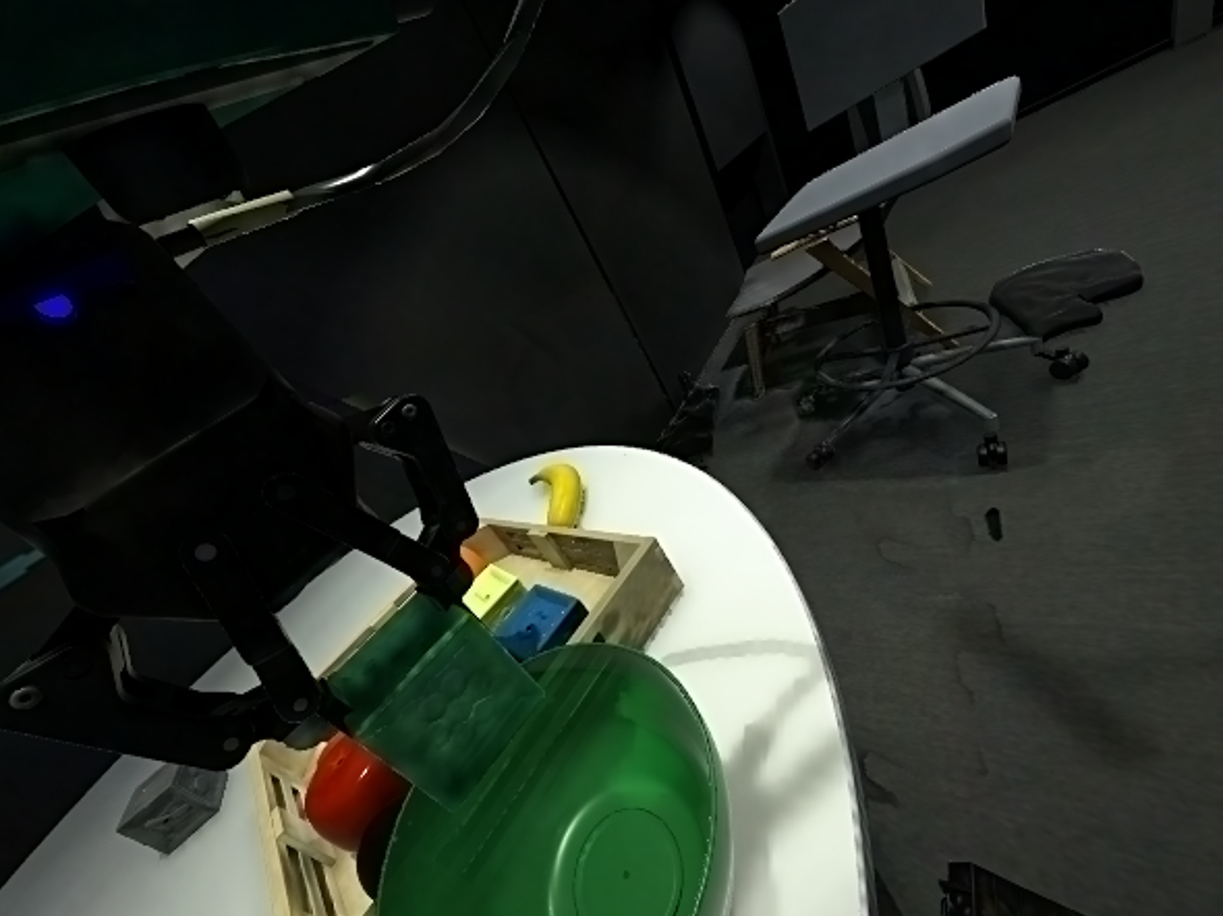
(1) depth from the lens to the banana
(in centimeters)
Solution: 53.1 cm
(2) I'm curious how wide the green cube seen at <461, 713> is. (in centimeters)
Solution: 7.4 cm
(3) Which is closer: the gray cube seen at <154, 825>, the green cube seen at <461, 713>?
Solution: The green cube
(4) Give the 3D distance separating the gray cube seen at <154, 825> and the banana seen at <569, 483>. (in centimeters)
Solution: 51.1 cm
